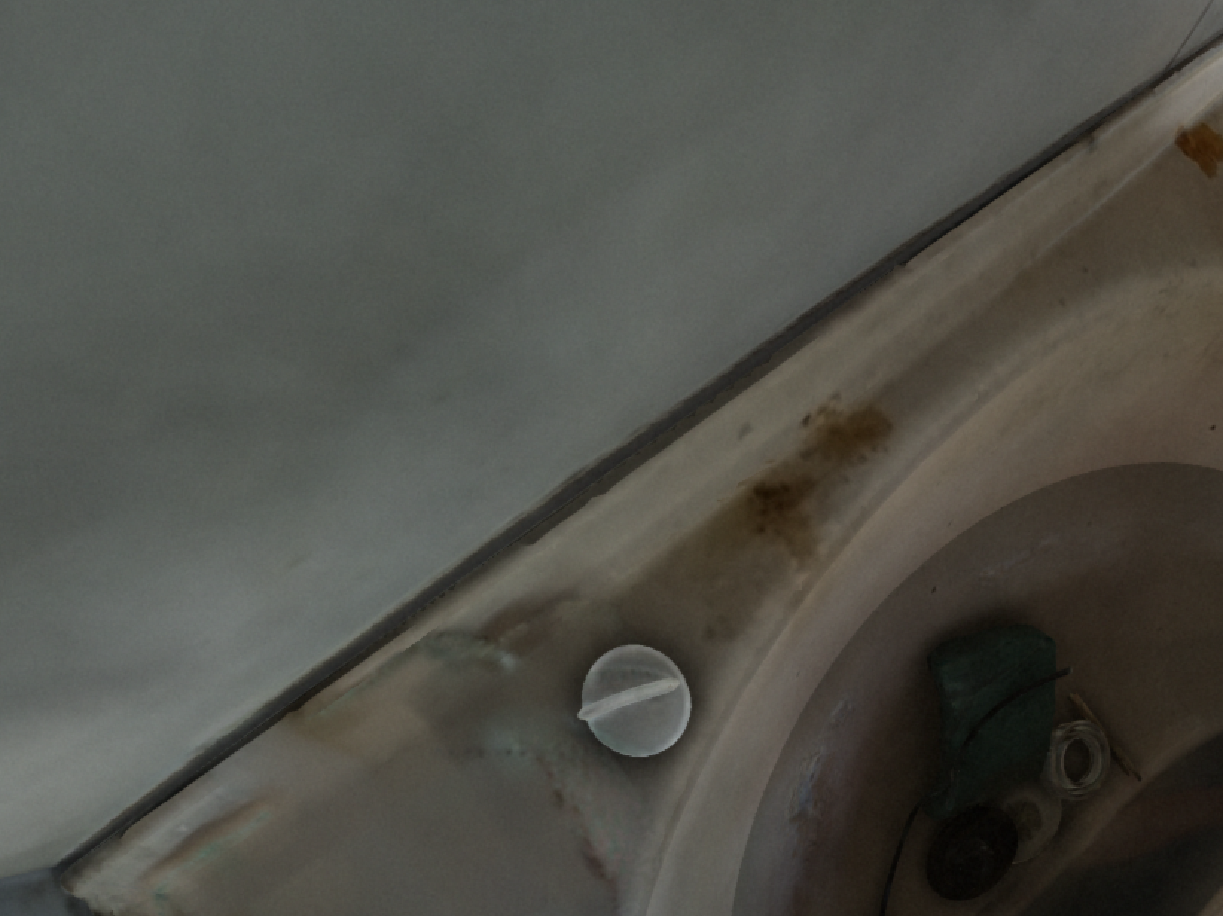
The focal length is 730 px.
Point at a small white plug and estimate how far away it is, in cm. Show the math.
Location: (640, 705)
Edges: (596, 661), (675, 740)
Span in the image = sqrt((675 - 596)**2 + (740 - 661)**2) = 112 px
Real span ~ 2.5 cm
Distance from the camera = focal length * real span / span in the image = 730 * 2.5 / 112 = 16.3 cm
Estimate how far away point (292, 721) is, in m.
0.143
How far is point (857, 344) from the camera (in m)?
0.172
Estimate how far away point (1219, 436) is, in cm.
27.6
